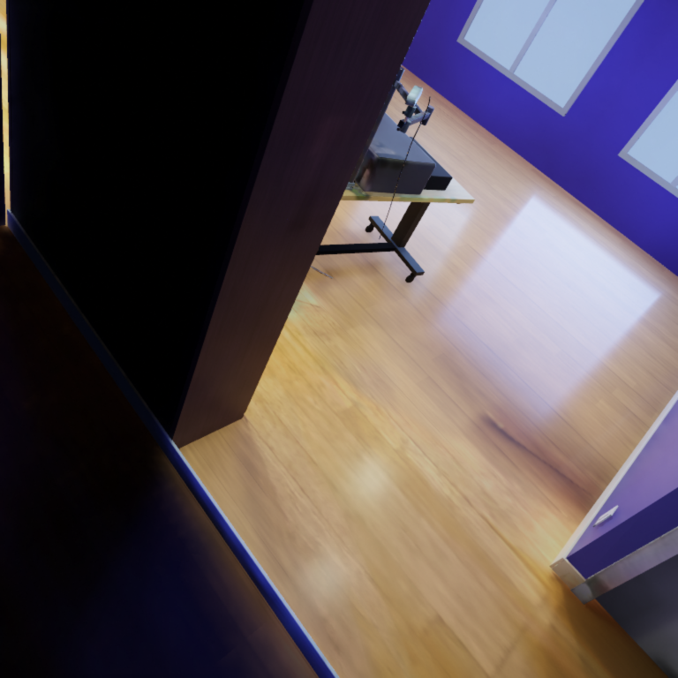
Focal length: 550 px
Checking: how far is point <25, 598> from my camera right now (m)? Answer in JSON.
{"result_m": 1.7}
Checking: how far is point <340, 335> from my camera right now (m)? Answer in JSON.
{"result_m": 3.0}
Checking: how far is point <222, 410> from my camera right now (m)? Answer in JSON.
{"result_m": 2.2}
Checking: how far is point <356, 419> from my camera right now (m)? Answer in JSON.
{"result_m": 2.7}
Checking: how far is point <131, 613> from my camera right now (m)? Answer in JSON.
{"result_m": 1.7}
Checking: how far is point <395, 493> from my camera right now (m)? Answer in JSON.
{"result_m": 2.5}
